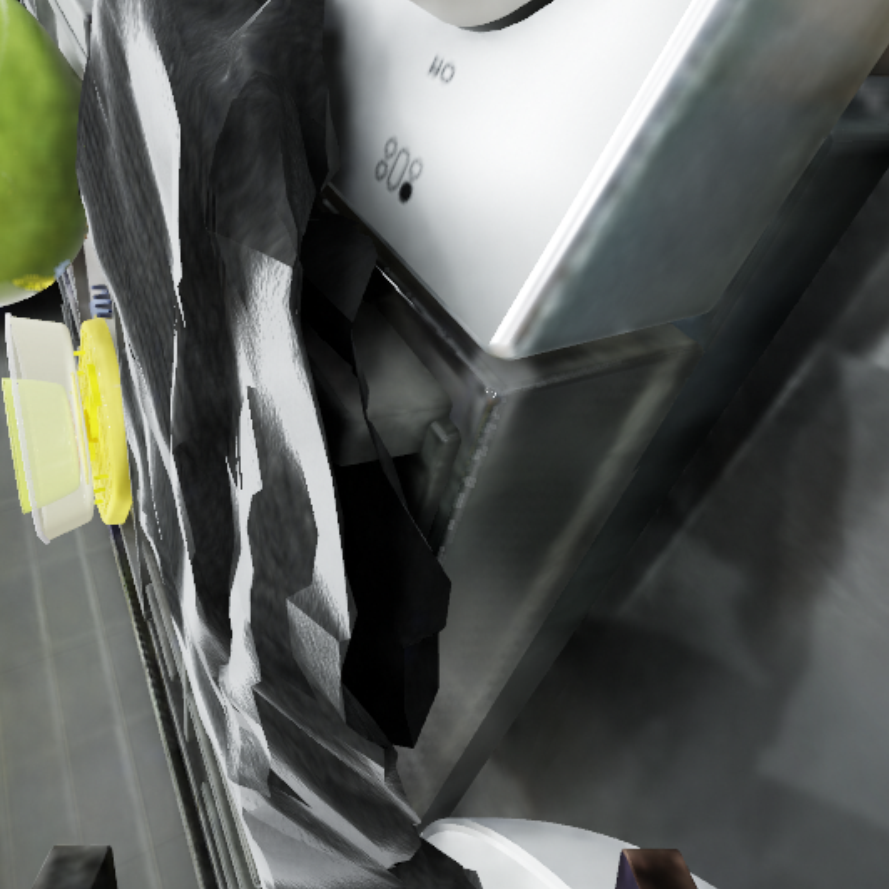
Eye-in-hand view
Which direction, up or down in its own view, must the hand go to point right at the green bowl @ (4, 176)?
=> I'd say up.
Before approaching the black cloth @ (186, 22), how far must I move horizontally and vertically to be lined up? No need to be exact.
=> The move is 0.04 metres left and 0.12 metres up.
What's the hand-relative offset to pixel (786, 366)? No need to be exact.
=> It's 0.09 metres right, 0.05 metres up and 0.07 metres forward.
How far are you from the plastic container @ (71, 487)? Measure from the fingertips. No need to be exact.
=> Around 0.42 metres to the plastic container @ (71, 487).
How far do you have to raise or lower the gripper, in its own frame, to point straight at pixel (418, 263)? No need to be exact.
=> Jog 0.08 metres up.
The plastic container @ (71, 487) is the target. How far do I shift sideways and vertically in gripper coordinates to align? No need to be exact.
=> In the tool frame, pointing the fingers straight at the plastic container @ (71, 487) calls for a shift of 0.21 metres left and 0.11 metres down.
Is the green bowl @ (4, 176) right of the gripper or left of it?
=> Left, that's it.
